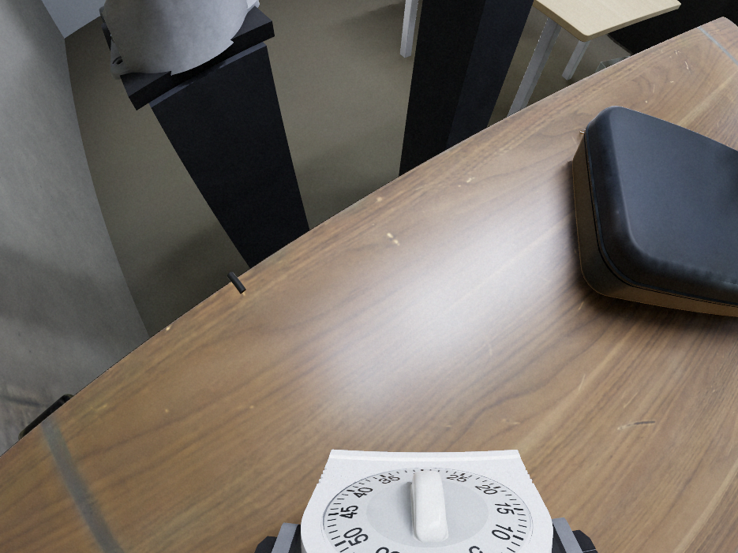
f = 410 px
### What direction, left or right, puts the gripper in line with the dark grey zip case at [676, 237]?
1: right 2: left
1

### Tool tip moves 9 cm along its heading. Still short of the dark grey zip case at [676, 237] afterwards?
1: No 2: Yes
2

